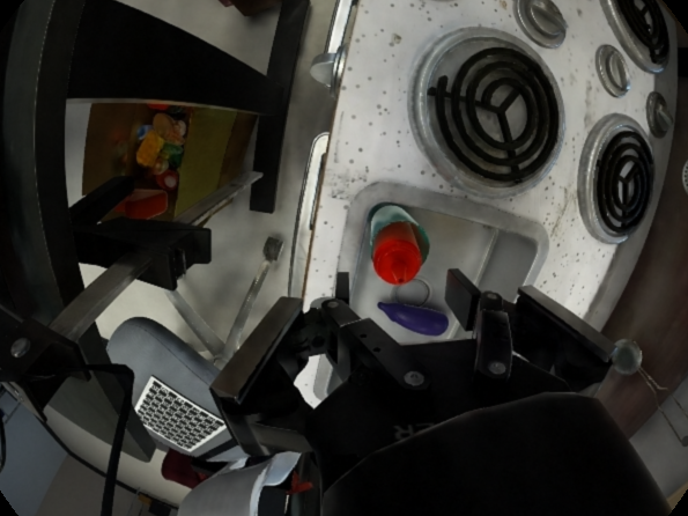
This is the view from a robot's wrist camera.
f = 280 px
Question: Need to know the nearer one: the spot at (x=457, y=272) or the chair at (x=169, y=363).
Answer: spot at (x=457, y=272)

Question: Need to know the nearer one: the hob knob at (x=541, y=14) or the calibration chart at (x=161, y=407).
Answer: hob knob

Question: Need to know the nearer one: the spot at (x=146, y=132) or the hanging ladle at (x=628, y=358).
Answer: hanging ladle at (x=628, y=358)

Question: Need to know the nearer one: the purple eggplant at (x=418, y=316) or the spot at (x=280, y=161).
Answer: purple eggplant at (x=418, y=316)

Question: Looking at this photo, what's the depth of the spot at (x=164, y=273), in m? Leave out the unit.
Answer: 0.122

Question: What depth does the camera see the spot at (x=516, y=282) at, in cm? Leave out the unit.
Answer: 24.0

